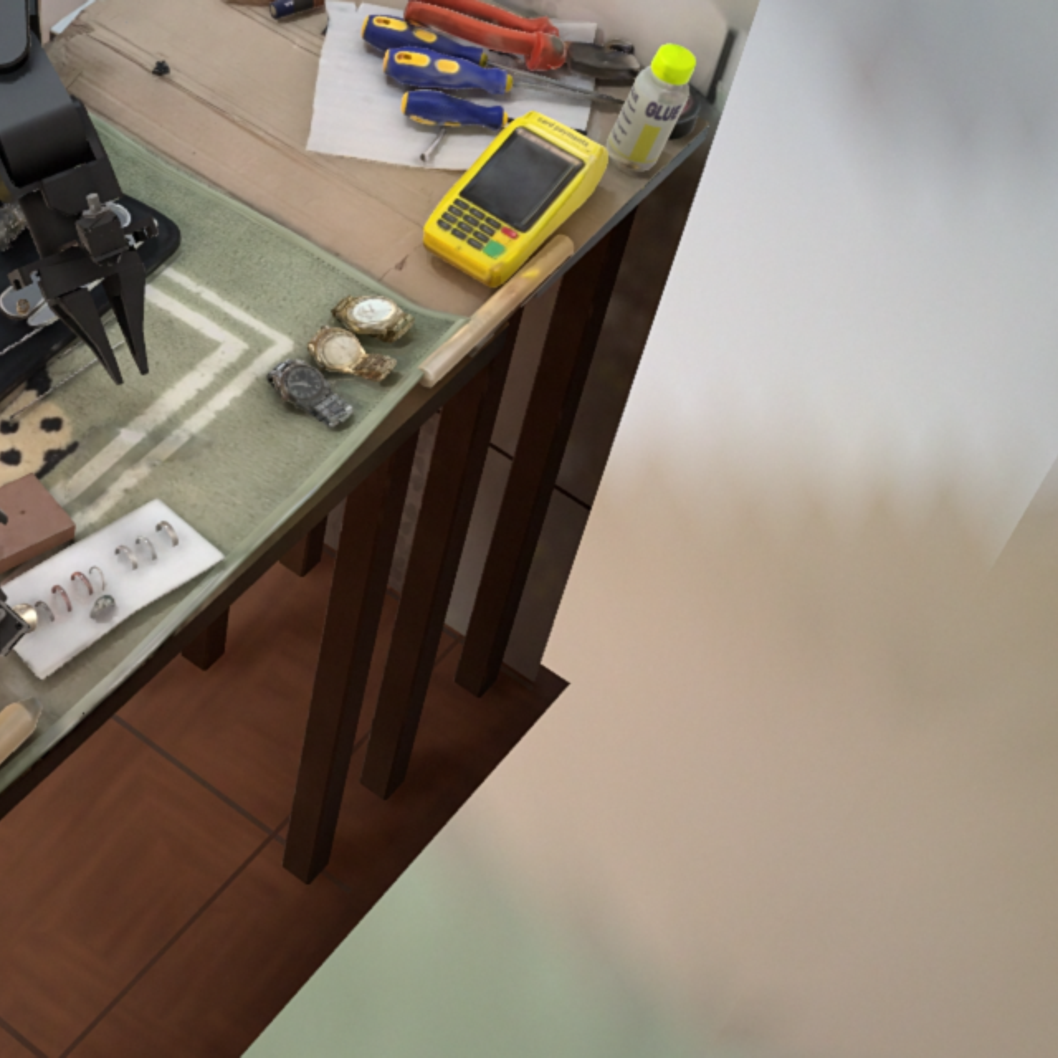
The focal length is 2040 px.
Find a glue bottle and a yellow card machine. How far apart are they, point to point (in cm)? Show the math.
Glue bottle: at (660, 98), depth ≈ 167.1 cm
Yellow card machine: at (539, 184), depth ≈ 164.4 cm
Difference across the image ≈ 12.7 cm
Depth difference = 167.1 - 164.4 = 2.7 cm
Straight-line distance = √(difference across the image² + depth difference²) = √(12.7² + 2.7²) = 13.0 cm
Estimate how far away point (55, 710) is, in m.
1.351
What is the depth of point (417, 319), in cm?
161.0
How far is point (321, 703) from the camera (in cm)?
201.0
